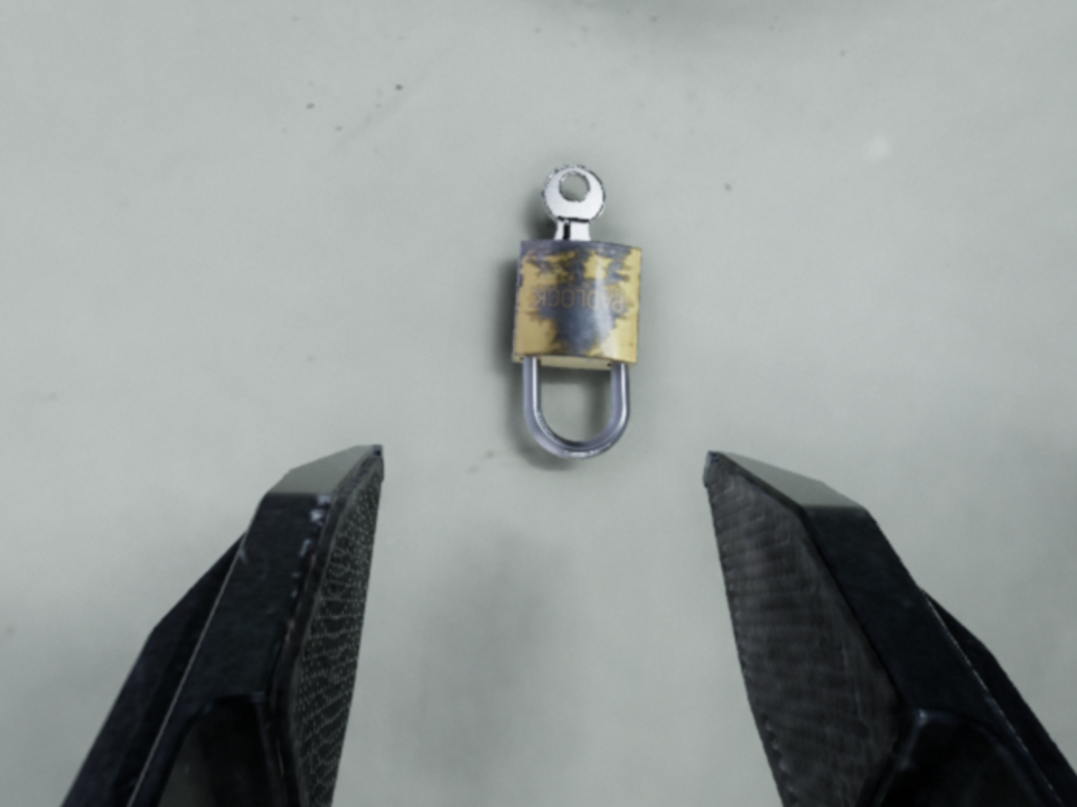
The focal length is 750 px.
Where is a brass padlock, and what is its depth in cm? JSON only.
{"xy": [588, 282], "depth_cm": 14.7}
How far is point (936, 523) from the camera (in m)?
0.16
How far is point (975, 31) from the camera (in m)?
0.17
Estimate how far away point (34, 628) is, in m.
0.14
